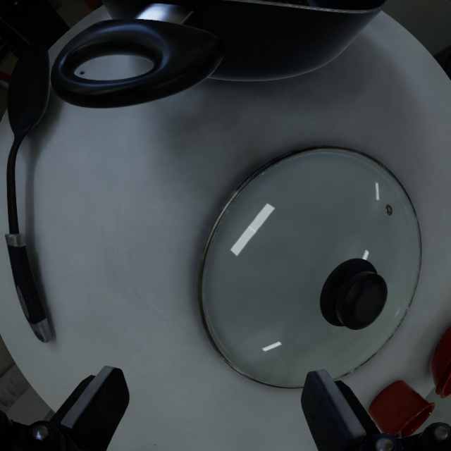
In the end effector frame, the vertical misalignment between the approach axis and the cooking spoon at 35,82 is 0.221 meters up.
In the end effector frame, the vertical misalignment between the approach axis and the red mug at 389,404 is 0.195 meters down.
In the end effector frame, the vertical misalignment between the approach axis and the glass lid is 0.032 meters up.
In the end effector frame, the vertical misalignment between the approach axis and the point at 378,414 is 0.216 meters down.
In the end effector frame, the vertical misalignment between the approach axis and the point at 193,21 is 0.168 meters up.
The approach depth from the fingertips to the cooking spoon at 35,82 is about 0.079 meters.
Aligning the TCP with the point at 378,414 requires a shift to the right.
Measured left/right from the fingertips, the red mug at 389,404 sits 0.238 meters right.
